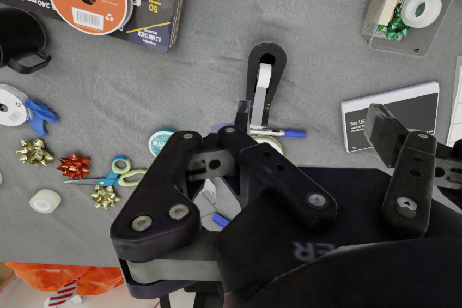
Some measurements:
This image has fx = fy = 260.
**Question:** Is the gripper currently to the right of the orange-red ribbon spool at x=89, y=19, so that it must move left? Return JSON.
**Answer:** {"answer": true}

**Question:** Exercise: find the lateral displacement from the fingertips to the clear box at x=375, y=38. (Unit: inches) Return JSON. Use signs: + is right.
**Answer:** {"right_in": 6.6}

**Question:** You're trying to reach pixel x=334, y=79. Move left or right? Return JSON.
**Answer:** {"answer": "right"}

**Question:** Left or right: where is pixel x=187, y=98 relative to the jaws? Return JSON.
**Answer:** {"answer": "left"}

